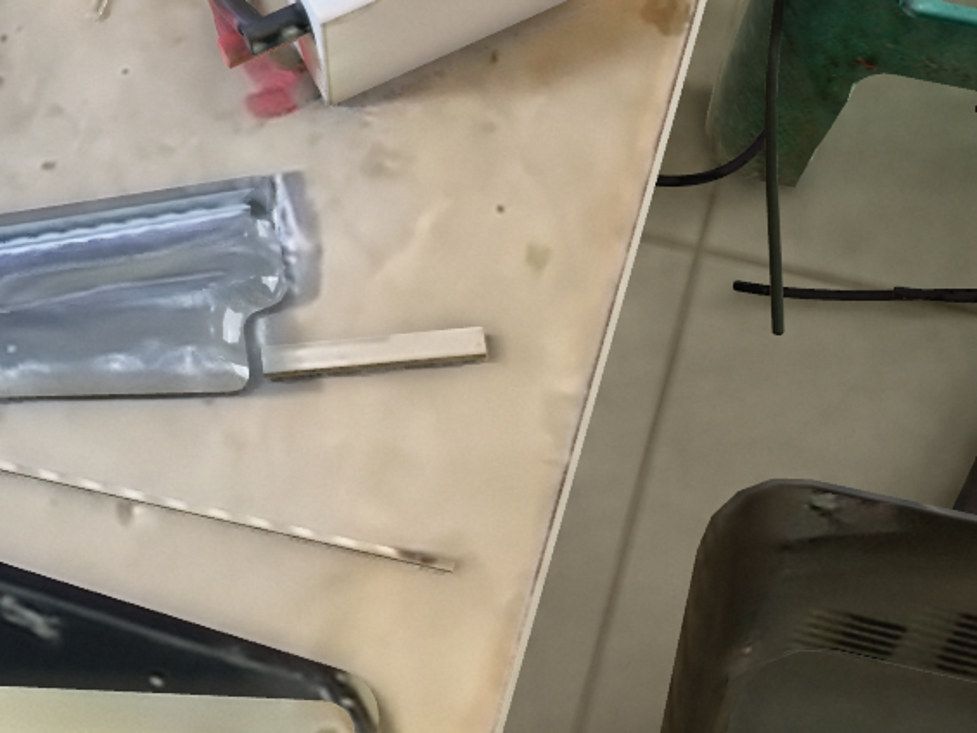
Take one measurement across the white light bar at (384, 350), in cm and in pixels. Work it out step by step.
Actual size ≈ 7.4 cm
Opposite edges: (263, 362), (484, 342)
Size in the image = sqrt((484 - 263)^2 + (362 - 342)^2) = 222 px
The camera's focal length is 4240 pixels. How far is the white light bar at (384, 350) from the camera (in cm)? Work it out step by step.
Depth = focal length * actual size / size in the image = 4240 * 7.4 / 222 = 141.3 cm
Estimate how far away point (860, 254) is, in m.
2.19
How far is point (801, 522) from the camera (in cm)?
168.2
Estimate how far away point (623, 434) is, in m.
2.15
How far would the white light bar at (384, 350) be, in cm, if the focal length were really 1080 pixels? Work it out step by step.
Depth = focal length * actual size / size in the image = 1080 * 7.4 / 222 = 36.0 cm
